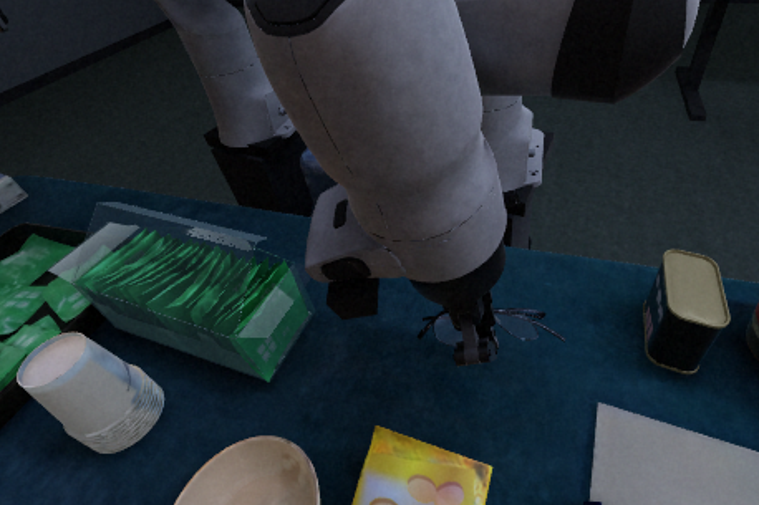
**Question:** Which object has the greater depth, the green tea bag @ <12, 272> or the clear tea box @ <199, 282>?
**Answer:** The green tea bag

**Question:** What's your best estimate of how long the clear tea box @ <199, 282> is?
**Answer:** About 273 millimetres

